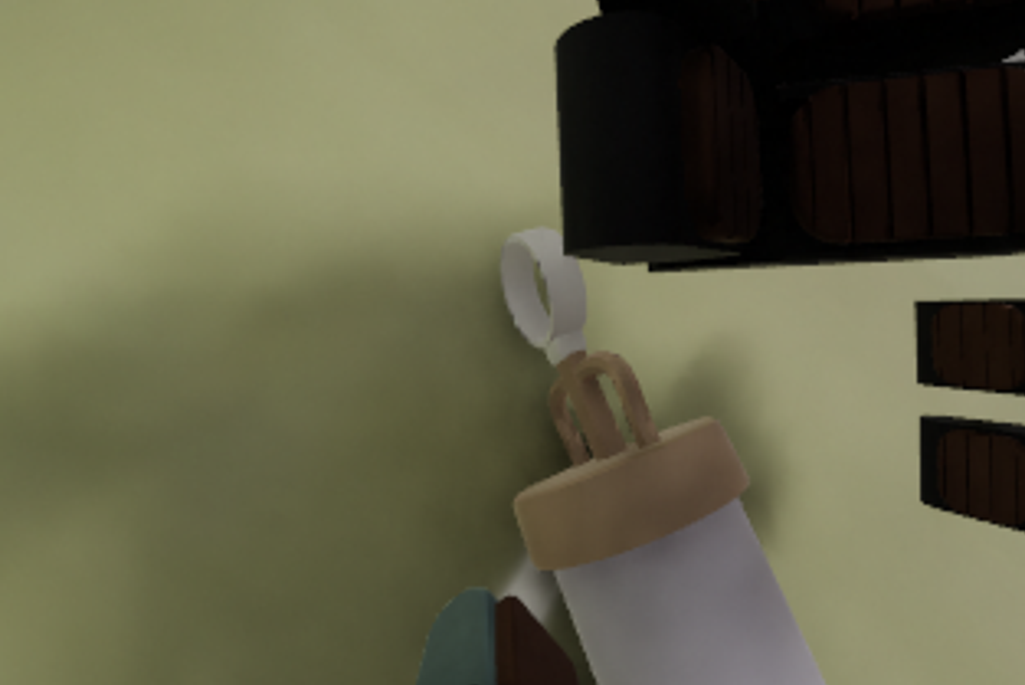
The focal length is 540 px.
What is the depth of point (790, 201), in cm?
6.3
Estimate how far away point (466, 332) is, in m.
0.17
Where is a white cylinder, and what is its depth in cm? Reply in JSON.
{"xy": [715, 614], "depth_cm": 10.4}
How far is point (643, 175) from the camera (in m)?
0.04
